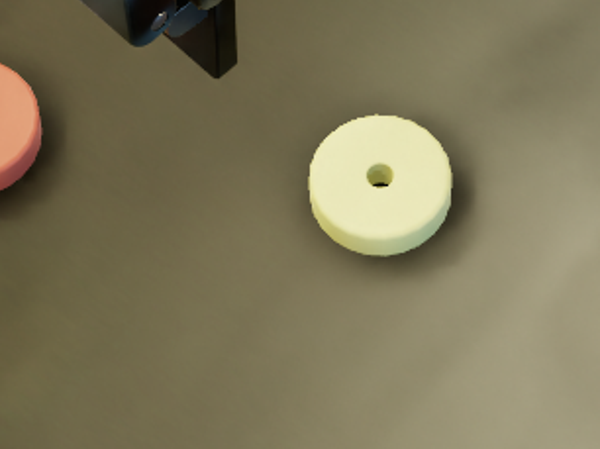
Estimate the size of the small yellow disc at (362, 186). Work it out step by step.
Real span ≈ 3.7 cm
Opposite edges: (310, 186), (450, 186)
Span in the image = 450 − 310 = 140 px
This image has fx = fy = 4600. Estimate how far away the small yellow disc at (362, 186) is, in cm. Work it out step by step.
Depth = focal length × real span / span in the image = 4600 × 3.7 / 140 = 121.6 cm
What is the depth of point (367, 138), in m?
1.203
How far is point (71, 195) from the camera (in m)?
1.208
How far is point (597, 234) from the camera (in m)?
1.202
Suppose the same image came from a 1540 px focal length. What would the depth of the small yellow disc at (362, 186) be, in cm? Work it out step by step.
Depth = focal length × real span / span in the image = 1540 × 3.7 / 140 = 40.7 cm
